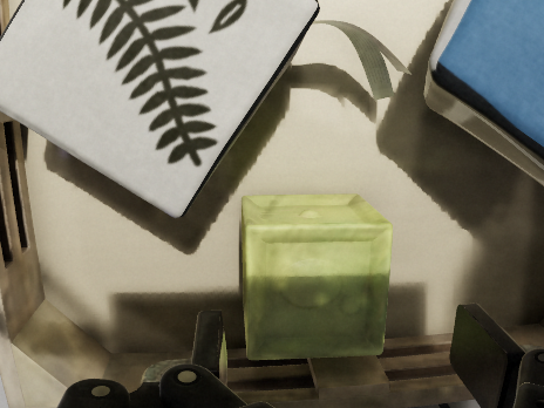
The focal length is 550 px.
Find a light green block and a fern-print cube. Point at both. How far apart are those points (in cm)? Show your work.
Light green block: at (291, 246), depth ≈ 19.3 cm
Fern-print cube: at (175, 8), depth ≈ 14.2 cm
Offset in the image plane ≈ 7.7 cm
Depth offset = 19.3 − 14.2 = 5.1 cm
Straight-line distance = √(offset in the image plane² + depth offset²) = √(7.7² + 5.1²) = 9.2 cm
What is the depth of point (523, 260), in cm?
24.1
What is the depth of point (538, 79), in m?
0.14
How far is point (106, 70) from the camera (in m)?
0.15
